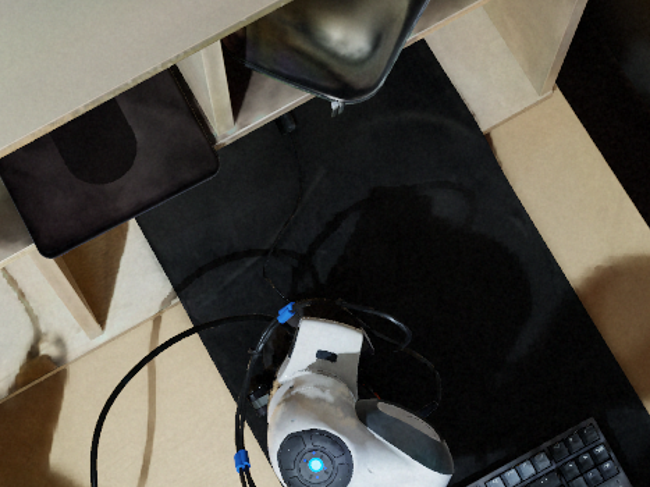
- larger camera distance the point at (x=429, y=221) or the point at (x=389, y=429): The point at (x=429, y=221)
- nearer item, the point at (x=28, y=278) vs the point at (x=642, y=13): The point at (x=28, y=278)
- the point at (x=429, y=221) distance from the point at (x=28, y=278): 0.47 metres
